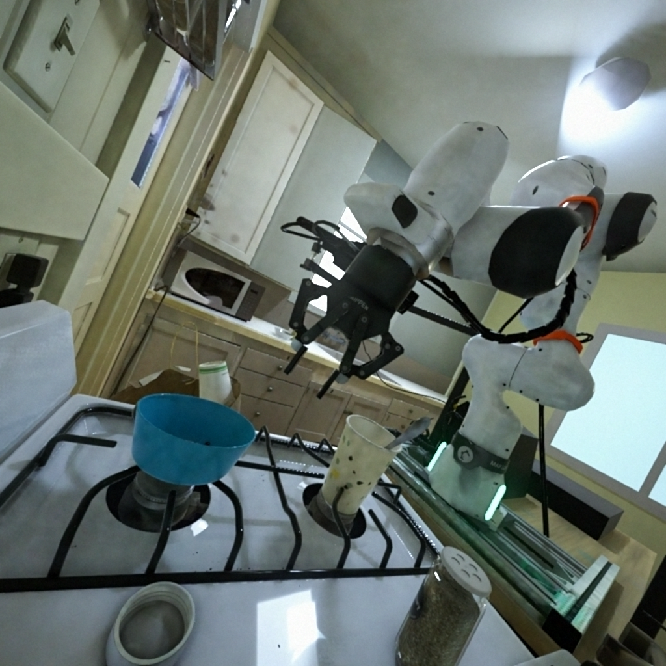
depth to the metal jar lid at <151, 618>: 18.1 centimeters.
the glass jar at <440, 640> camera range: 20.5 centimeters.
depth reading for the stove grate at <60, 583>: 18.0 centimeters.
